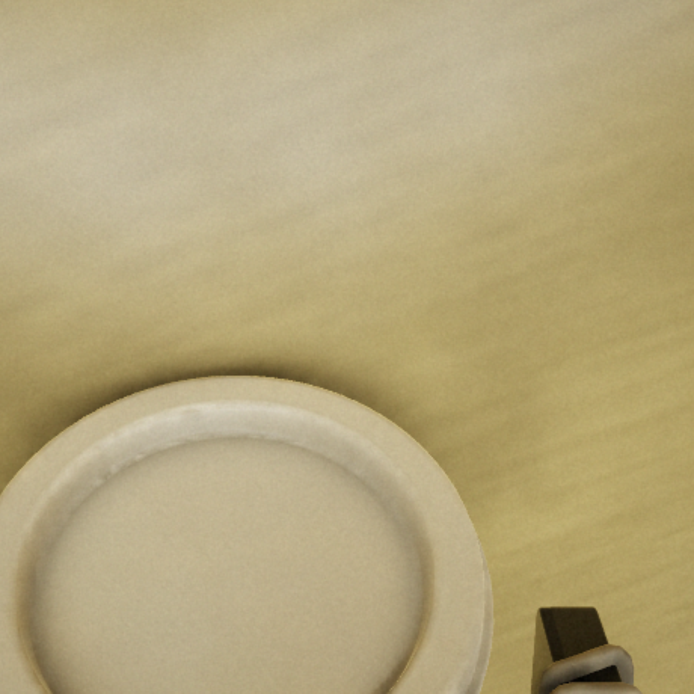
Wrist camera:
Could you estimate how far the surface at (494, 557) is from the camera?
16.0 centimetres
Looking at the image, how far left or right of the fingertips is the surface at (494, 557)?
3.0 centimetres to the right
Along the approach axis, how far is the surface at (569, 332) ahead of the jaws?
1.1 centimetres
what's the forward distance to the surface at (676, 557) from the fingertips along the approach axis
3.1 centimetres
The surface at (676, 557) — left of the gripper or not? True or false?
False
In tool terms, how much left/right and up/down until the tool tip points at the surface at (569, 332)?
3.6 centimetres to the right / 3.8 centimetres up
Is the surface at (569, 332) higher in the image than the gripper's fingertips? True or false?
True
